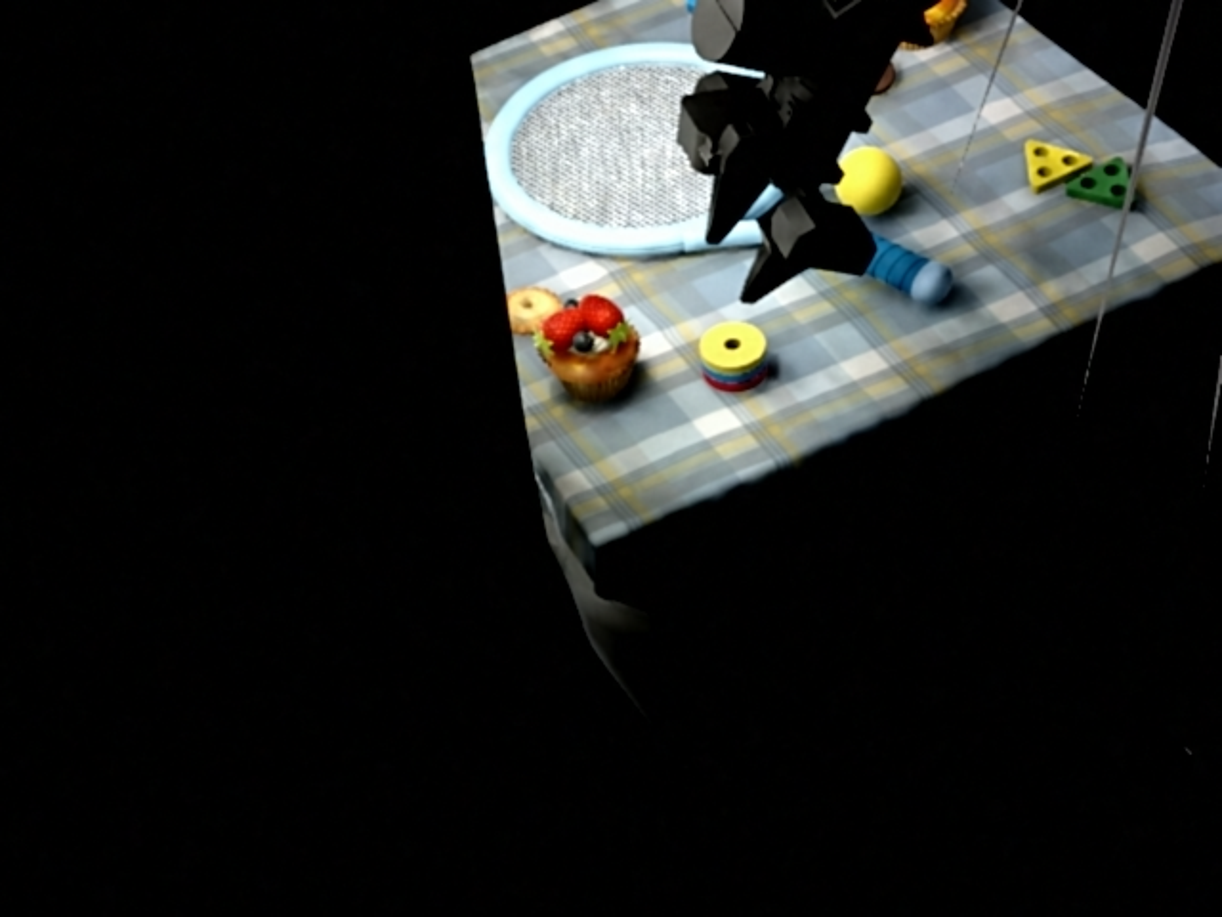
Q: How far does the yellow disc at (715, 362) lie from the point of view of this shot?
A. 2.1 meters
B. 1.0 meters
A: A
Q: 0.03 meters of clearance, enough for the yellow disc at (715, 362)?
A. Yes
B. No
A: B
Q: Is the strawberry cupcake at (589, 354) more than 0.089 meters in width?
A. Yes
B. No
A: B
